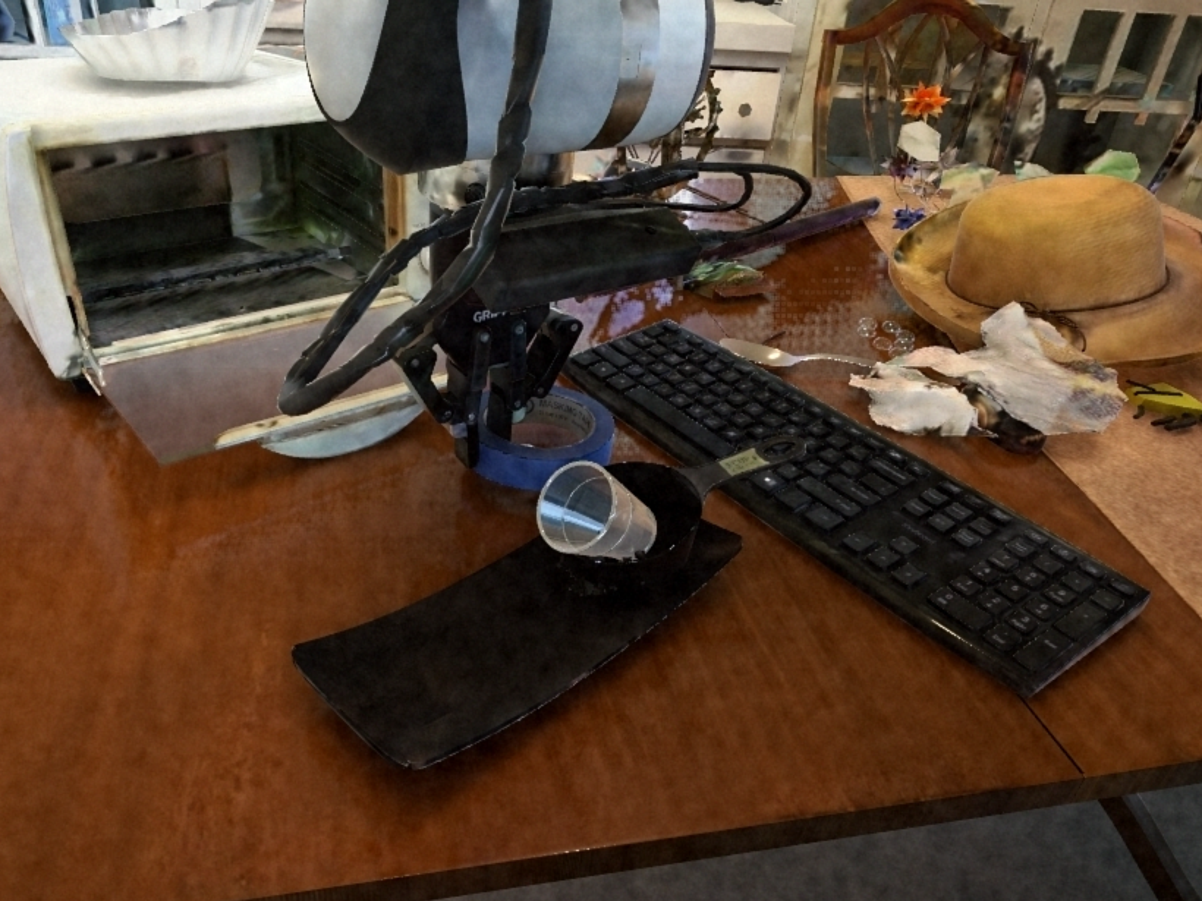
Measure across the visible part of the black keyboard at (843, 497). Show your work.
Actual size ≈ 42.9 cm
Endpoints: (593, 346), (1094, 648)
Apparent size = sqrt((1094 - 593)^2 + (648 - 346)^2) = 585 px
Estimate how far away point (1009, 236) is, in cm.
85.0
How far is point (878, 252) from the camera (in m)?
1.100
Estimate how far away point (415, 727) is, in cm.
44.3
